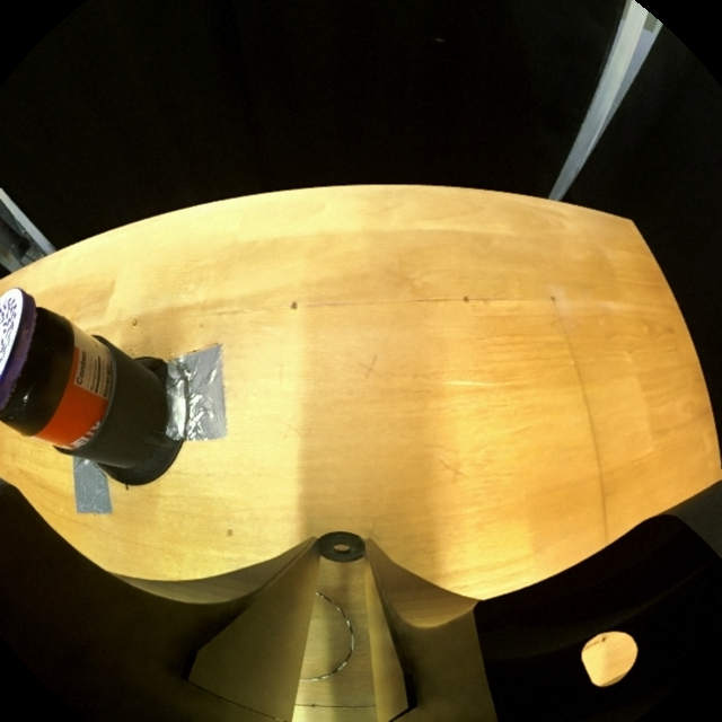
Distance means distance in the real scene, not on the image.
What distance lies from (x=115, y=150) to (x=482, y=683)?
0.73 metres

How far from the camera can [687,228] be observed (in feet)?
0.72

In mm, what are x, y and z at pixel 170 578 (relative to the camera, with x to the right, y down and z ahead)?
(-133, 152, 153)

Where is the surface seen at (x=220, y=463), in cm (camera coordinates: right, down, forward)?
(-9.4, 6.8, 18.7)

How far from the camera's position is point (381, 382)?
20.9 cm

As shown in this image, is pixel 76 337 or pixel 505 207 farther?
pixel 505 207

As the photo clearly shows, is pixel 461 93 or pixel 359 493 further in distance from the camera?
pixel 461 93

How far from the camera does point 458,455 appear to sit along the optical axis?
0.19 m

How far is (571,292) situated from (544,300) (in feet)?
0.13

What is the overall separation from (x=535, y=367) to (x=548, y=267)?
0.11 m

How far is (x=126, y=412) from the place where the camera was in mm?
146

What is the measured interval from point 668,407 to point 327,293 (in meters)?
0.34

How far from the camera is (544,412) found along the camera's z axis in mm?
200

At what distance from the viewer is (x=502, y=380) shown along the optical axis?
0.686 feet

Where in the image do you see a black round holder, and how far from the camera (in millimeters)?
[151,397], 174 millimeters

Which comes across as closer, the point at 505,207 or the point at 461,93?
the point at 505,207

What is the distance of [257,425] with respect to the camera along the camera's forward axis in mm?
197

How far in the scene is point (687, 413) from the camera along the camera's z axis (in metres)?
0.19

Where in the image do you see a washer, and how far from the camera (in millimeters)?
[350,537], 99 millimeters
